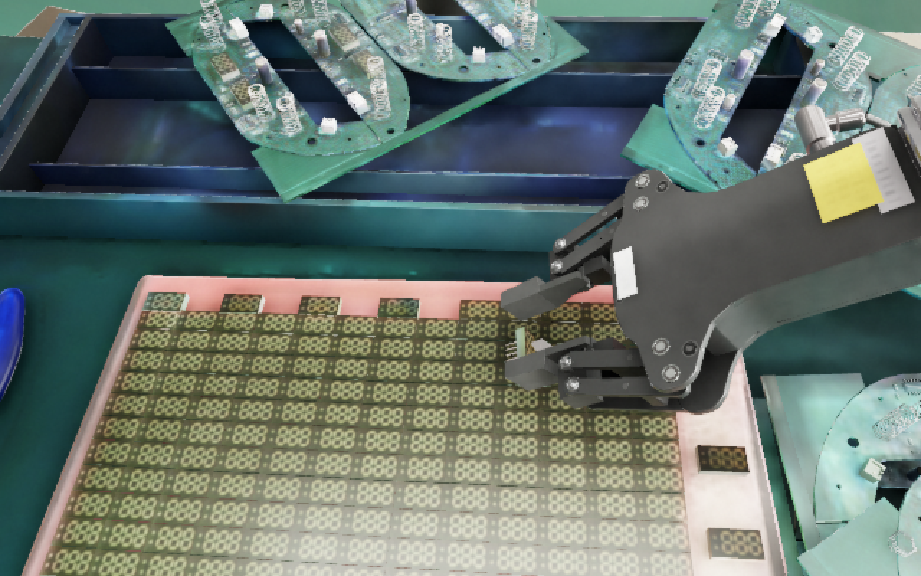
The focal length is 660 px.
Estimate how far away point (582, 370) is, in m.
0.244
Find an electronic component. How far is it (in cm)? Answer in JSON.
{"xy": [405, 304], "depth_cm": 30.9}
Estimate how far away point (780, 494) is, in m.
0.275
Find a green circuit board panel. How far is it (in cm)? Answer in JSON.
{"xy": [271, 117], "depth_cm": 36.2}
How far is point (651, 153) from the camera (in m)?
0.320
